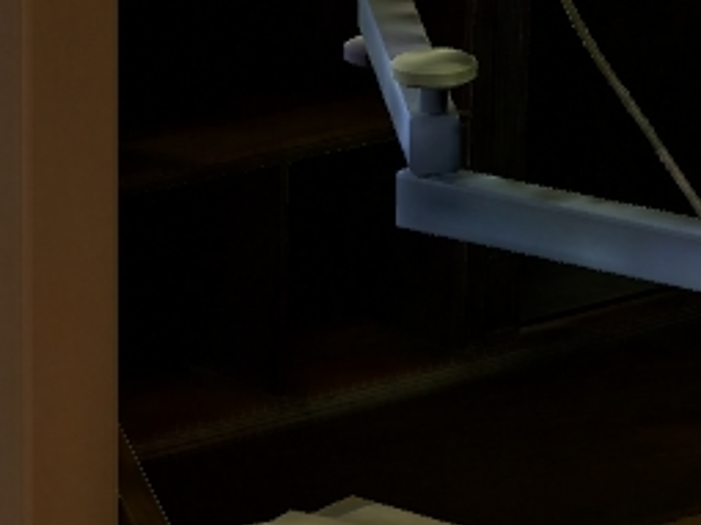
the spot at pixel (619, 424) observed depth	3.5 metres
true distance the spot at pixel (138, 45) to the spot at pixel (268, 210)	0.2 metres
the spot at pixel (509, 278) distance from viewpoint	3.6 metres
